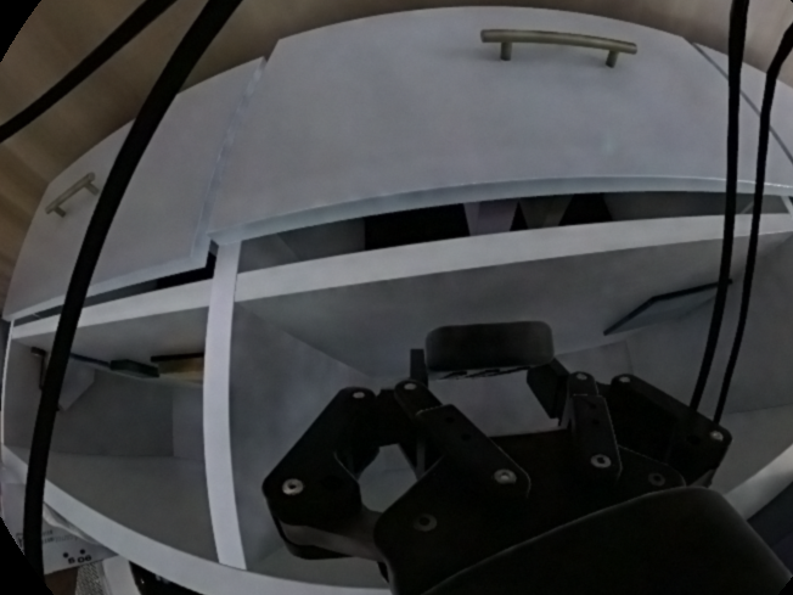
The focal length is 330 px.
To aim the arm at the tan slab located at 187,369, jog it twenty-eight centimetres left and seven centimetres down.
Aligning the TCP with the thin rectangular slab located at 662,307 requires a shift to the right.
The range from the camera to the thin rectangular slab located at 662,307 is thirty-one centimetres.
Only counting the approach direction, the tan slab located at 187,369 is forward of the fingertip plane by eleven centimetres.
